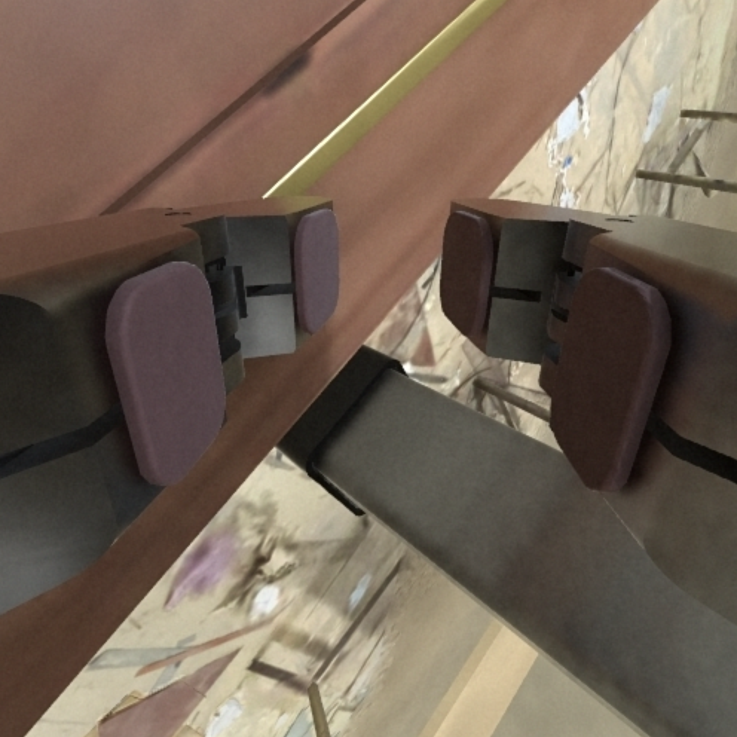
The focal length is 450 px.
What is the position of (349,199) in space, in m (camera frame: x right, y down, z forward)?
(-0.007, -0.066, 0.179)

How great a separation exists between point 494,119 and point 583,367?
0.200m

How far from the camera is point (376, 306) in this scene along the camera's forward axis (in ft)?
0.692

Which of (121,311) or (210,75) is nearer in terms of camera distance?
(121,311)

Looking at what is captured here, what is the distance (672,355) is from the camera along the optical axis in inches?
2.02

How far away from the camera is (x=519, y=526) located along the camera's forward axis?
0.316 m

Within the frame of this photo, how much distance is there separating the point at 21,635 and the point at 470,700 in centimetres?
181.9

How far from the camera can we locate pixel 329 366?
203 millimetres

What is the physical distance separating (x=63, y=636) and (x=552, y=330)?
0.189m

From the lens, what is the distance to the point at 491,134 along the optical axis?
0.225 m

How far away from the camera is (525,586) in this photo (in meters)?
0.293

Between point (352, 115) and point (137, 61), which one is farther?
point (352, 115)

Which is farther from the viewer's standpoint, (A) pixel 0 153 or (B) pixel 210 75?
(B) pixel 210 75

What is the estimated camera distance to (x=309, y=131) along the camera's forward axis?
0.157 meters

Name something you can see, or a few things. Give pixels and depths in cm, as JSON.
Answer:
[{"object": "long gold strip", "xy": [464, 27], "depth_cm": 18.6}]

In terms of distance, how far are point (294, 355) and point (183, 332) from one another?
124 mm

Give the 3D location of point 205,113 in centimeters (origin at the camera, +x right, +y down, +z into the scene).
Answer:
(-4.7, -7.4, 13.2)

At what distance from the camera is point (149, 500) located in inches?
2.48
